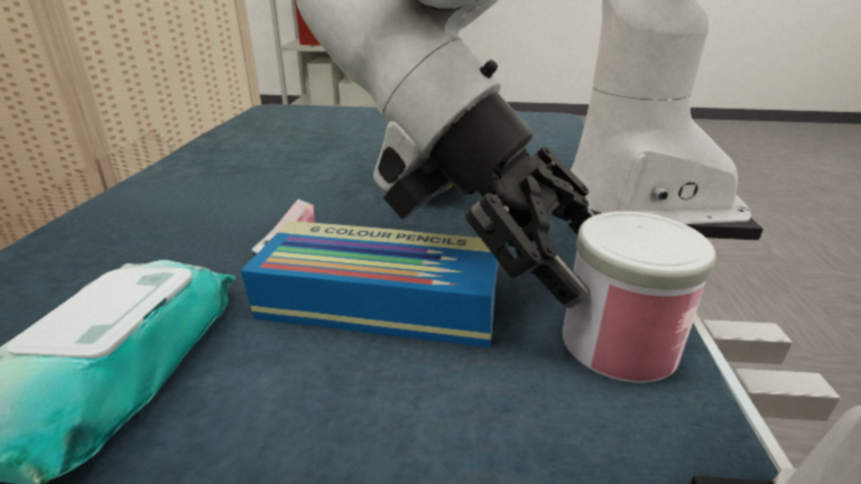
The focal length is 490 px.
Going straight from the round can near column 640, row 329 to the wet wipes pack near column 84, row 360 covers 14 inches.
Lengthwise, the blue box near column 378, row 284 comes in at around 8 inches.
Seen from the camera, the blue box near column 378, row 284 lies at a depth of 16 inches.
